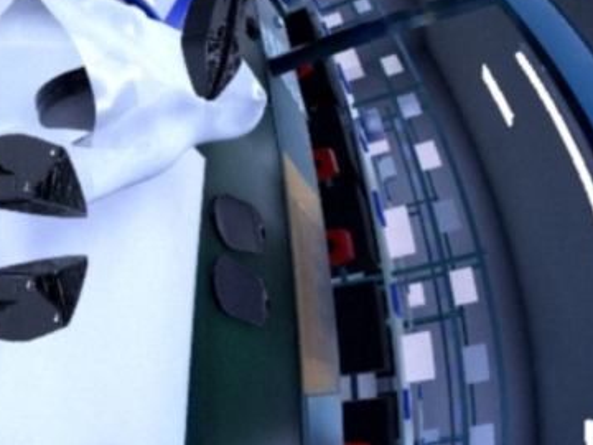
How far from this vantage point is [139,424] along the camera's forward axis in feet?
1.006

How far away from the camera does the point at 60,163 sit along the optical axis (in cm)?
13.6

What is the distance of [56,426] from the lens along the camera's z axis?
0.222m

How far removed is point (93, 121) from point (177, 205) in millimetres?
179

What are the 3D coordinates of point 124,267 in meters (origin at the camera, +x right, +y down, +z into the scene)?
(-0.169, 0.045, 0.348)

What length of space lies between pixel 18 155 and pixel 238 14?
0.277 metres

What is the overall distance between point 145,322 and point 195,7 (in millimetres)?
305

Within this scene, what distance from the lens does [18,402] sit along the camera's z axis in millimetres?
198

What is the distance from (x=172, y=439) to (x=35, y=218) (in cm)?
26.5

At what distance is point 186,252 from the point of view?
0.462 meters

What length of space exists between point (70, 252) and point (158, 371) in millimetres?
157

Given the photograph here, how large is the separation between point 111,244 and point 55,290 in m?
0.227

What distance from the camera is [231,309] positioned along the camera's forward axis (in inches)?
21.01

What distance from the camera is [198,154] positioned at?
556mm

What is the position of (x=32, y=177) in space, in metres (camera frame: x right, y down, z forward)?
(-0.093, -0.017, 0.112)

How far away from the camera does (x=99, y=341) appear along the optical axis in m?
0.292

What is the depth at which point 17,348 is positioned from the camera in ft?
0.695

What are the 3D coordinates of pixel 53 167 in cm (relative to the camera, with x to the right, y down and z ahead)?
(-9.5, -2.3, 12.9)
